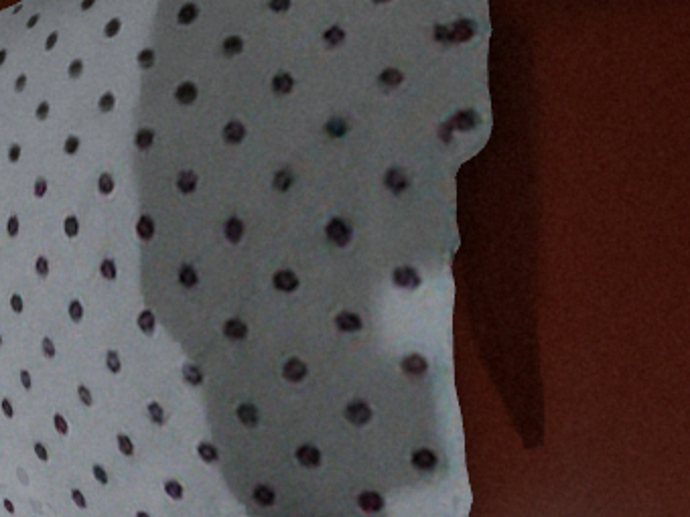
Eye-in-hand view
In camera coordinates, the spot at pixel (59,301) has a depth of 15 centimeters.
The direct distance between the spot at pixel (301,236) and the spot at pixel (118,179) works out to 6 centimeters.
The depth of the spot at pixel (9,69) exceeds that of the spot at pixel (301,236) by 3 centimeters.
